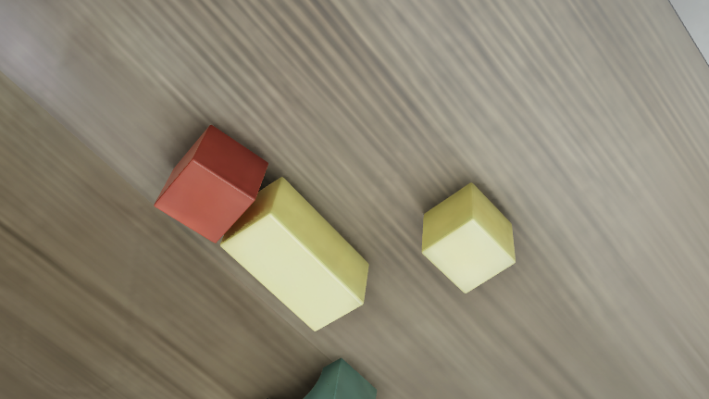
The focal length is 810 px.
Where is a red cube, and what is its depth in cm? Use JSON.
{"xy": [225, 194], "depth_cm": 31.6}
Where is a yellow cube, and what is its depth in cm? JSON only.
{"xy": [448, 233], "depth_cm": 33.0}
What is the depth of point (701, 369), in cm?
41.3
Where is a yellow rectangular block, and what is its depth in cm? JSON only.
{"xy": [309, 263], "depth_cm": 33.5}
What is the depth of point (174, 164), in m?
0.341
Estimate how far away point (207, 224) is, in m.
0.324
